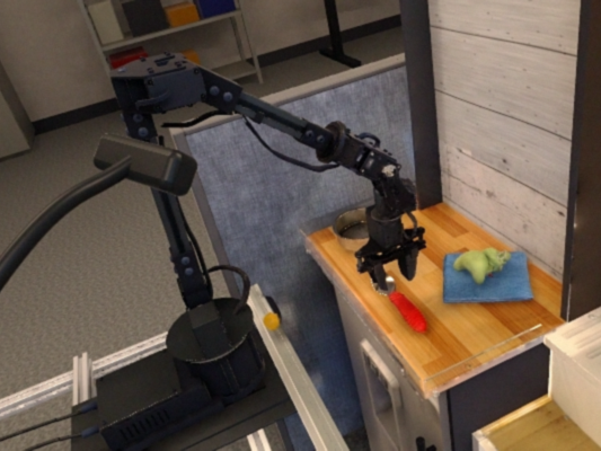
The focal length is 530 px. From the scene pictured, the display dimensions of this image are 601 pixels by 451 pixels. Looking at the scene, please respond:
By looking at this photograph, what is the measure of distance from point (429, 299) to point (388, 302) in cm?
5.6

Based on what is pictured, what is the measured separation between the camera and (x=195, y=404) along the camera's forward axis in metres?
0.611

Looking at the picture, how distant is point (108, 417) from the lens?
0.591 m

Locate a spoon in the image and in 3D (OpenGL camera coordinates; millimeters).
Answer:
[416, 317], at (151, -119, -679)

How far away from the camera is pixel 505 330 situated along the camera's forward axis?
0.648m

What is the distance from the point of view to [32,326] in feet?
6.341

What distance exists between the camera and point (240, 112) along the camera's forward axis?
0.525 metres

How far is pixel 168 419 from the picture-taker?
1.988 ft

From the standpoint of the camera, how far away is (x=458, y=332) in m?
0.664

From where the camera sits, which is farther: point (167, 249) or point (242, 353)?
point (167, 249)

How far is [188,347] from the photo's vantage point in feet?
1.988

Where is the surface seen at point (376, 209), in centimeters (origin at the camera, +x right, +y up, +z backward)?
(9.4, 2.0, -65.5)

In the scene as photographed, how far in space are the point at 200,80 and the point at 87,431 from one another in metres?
0.410

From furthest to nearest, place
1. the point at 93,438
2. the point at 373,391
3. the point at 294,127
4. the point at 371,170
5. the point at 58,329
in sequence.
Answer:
the point at 58,329
the point at 373,391
the point at 93,438
the point at 371,170
the point at 294,127

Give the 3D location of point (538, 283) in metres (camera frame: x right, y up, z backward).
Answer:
(0.323, -0.079, -0.706)

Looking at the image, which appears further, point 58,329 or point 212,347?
point 58,329

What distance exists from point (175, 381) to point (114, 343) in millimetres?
1246

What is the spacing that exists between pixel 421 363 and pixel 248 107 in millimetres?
362
